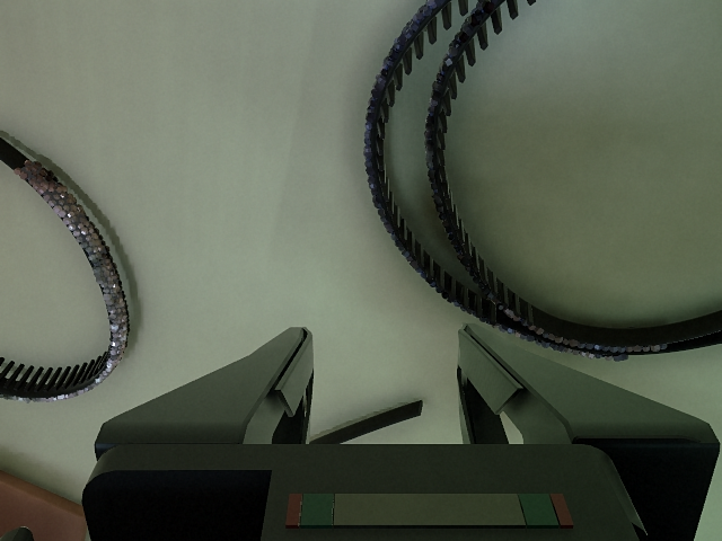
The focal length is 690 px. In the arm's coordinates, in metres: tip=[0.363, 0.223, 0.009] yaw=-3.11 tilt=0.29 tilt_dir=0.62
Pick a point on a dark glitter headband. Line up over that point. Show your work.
Dark glitter headband: at (696, 329)
Where the gripper would land: (429, 217)
Error right in the image ≈ 0.087 m
Error up in the image ≈ -0.023 m
Image right, in the arm's axes = (cos(yaw), sin(yaw)) = (cos(-3.11), sin(-3.11)) = (-1.000, -0.032)
Image up, in the arm's axes = (-sin(yaw), cos(yaw)) = (0.032, -1.000)
Move = error right · image right + error up · image up = 0.087 · (-1.000, -0.032) + (-0.023) · (0.032, -1.000) = (-0.088, 0.020) m
Target = tip + move = (0.363, 0.223) + (-0.088, 0.020) = (0.275, 0.243) m
Length of the move = √((-0.088)² + 0.020²) = 0.090 m
Already lined up (within 0.02 m)? 0.090 ≥ 0.02, so no
